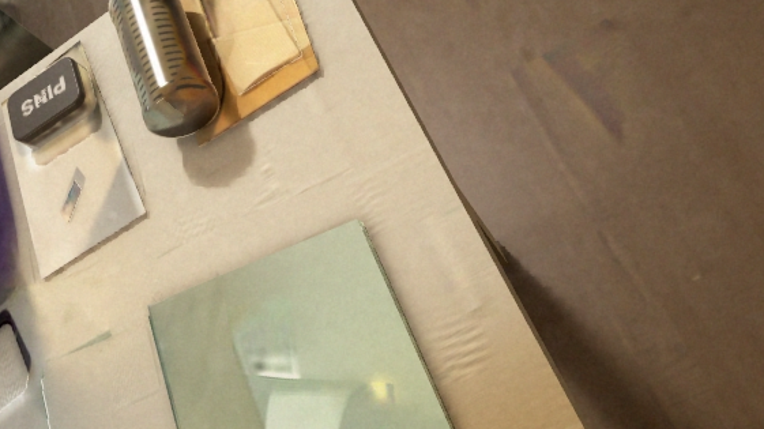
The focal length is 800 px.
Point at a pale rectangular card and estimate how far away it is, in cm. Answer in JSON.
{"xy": [94, 170], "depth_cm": 86.1}
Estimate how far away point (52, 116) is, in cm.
87.5
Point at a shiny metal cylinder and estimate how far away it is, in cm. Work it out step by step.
Pixel: (143, 30)
Edge pixels: (128, 67), (197, 44)
Size in the image = √((197 - 128)² + (67 - 44)²) = 73 px
Actual size ≈ 7.2 cm
Depth = focal length · actual size / size in the image = 800 · 7.2 / 73 = 78.9 cm
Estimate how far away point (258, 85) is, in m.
0.796
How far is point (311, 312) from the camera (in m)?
0.688
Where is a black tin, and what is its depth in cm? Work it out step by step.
Pixel: (36, 121)
Edge pixels: (12, 129), (89, 77)
Size in the image = √((89 - 12)² + (129 - 77)²) = 93 px
Actual size ≈ 10.4 cm
Depth = focal length · actual size / size in the image = 800 · 10.4 / 93 = 89.5 cm
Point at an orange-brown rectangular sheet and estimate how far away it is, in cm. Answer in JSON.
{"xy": [237, 110], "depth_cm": 79.8}
